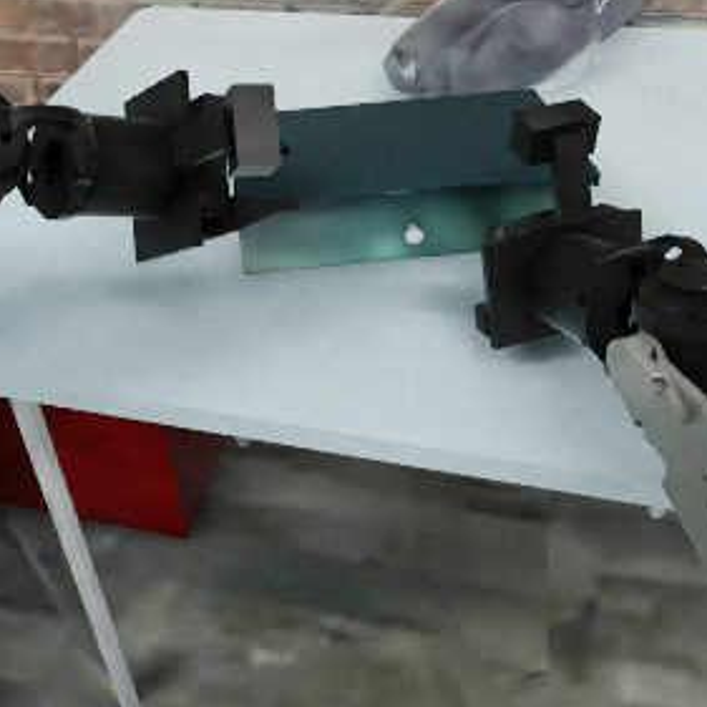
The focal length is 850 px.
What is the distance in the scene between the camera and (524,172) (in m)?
0.563

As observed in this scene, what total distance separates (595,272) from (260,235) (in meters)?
0.231

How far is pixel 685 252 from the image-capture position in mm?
415

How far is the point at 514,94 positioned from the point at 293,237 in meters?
0.222

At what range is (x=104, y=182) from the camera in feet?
1.404

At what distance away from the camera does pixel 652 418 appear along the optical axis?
15.21 inches

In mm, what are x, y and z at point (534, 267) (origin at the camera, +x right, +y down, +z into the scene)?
(103, -53, 497)

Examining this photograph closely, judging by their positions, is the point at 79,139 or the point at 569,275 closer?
the point at 79,139

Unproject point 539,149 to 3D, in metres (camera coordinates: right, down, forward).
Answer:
(0.103, -0.117, 0.470)

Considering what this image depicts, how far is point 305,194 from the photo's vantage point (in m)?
0.547

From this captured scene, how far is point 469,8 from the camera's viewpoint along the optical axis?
78.1cm

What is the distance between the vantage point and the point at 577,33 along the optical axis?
75.1 centimetres

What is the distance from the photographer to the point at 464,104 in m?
0.644

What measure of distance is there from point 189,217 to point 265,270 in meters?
0.145

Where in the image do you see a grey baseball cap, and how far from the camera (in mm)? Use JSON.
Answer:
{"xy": [559, 6], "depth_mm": 743}

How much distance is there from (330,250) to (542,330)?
0.159 meters
